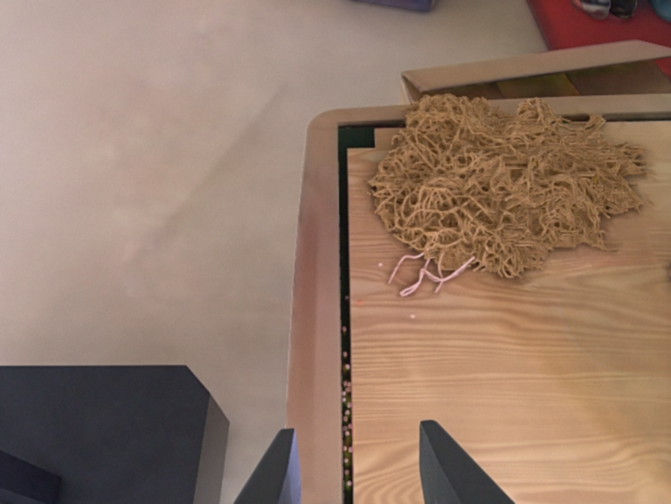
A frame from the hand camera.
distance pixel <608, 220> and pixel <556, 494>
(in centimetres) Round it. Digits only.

36

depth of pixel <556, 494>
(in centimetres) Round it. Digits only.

49

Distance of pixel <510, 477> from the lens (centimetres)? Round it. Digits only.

50

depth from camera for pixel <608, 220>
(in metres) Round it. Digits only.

0.67

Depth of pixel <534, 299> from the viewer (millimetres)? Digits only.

607

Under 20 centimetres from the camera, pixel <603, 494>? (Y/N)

N

